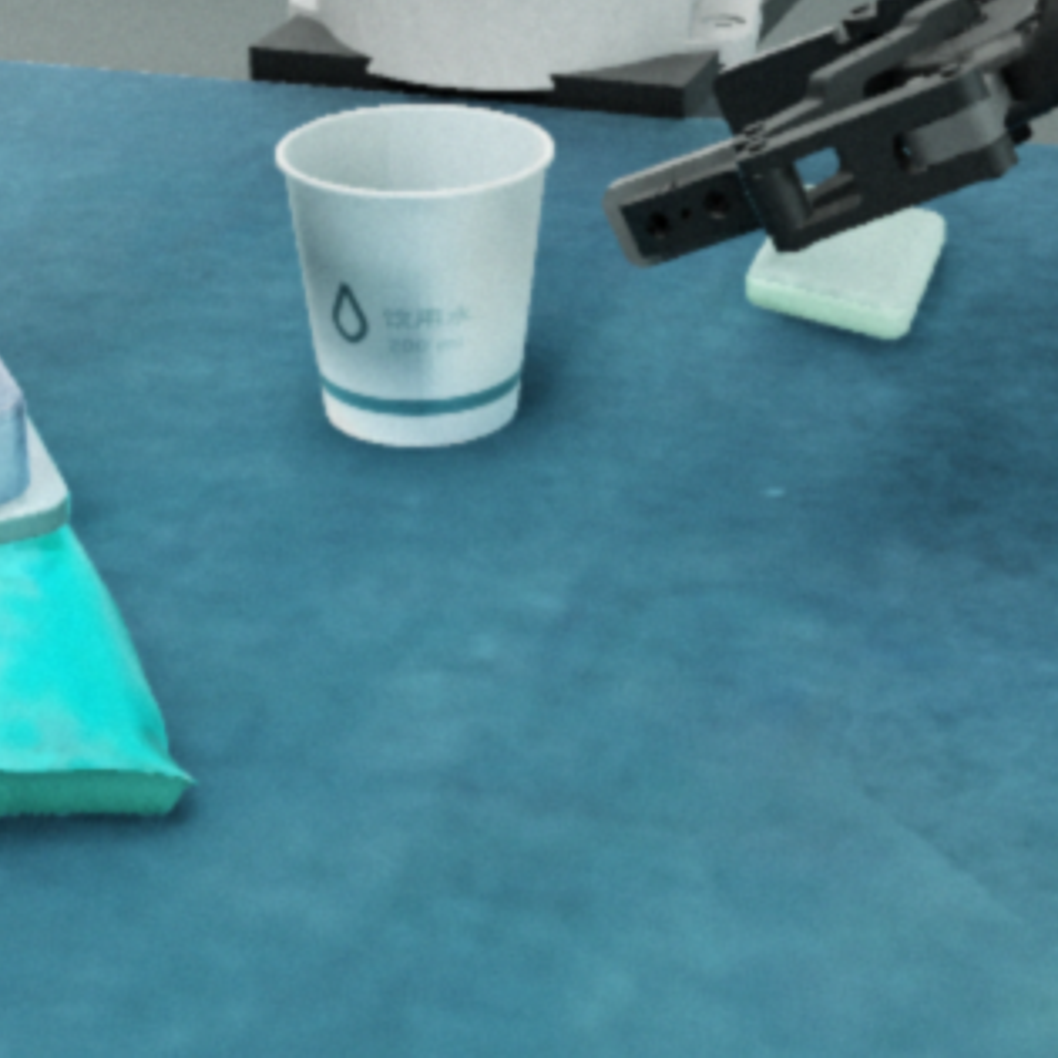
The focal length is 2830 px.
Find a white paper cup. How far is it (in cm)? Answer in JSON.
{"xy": [461, 199], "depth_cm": 72.7}
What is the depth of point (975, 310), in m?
0.842
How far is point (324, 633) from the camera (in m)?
0.664
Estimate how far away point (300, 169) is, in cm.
77.2
